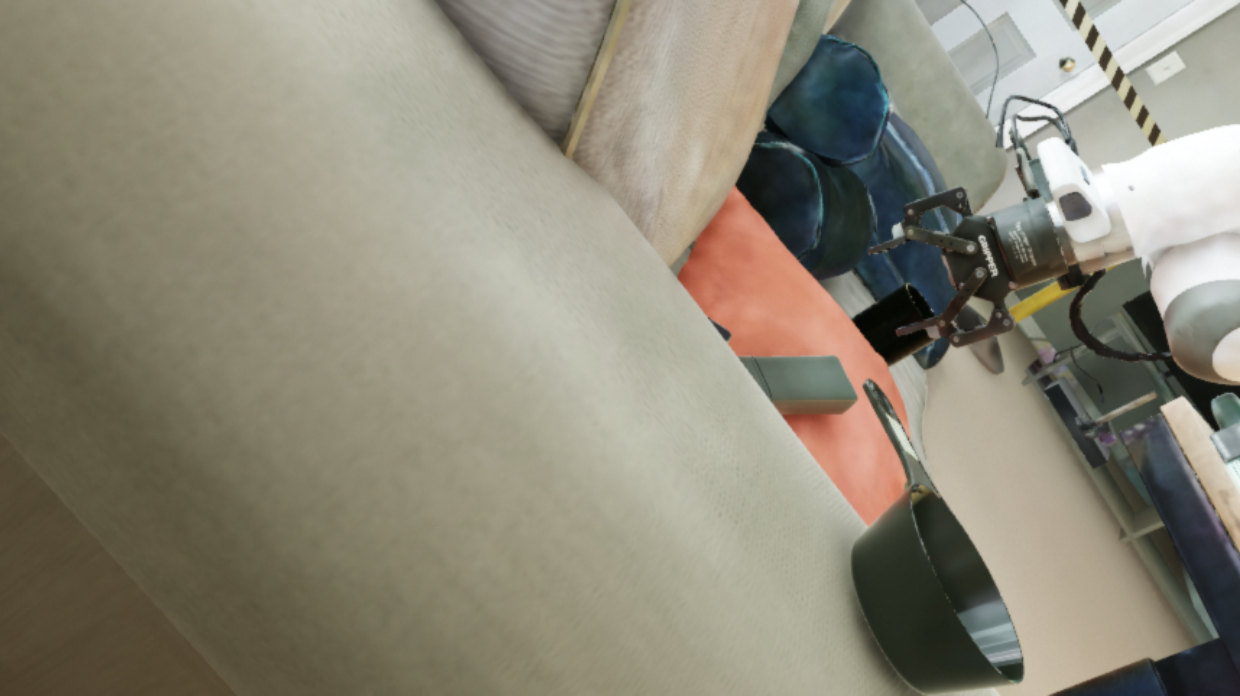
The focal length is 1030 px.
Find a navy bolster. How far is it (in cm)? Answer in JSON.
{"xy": [833, 123], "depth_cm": 122.4}
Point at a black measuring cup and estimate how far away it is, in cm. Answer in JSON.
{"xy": [945, 582], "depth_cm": 48.6}
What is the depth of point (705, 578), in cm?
38.9
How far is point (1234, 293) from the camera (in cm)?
82.8
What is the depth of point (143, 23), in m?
0.329
